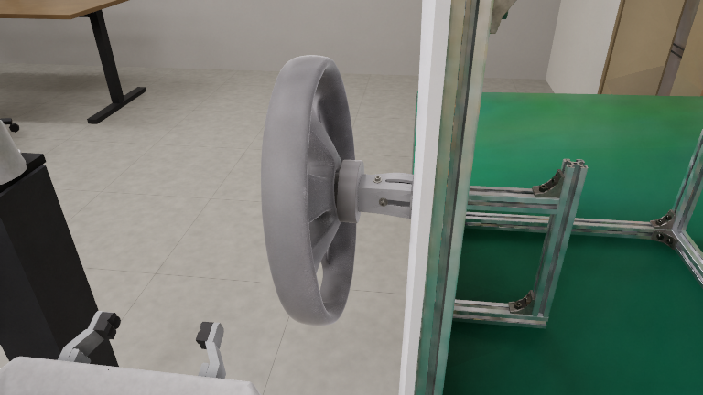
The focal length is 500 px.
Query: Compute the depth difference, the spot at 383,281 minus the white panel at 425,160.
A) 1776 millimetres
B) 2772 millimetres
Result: A
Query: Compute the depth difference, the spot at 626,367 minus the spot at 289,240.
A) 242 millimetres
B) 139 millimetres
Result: B
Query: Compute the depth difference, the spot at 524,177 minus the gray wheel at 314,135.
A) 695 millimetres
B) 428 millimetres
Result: B
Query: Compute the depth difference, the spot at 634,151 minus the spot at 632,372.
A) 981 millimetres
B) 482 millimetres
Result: B
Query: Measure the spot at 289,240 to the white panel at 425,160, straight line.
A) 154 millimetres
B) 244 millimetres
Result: B
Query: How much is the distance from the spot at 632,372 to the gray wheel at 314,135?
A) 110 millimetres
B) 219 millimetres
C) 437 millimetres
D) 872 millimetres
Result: C
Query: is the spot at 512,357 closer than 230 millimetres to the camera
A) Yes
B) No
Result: B
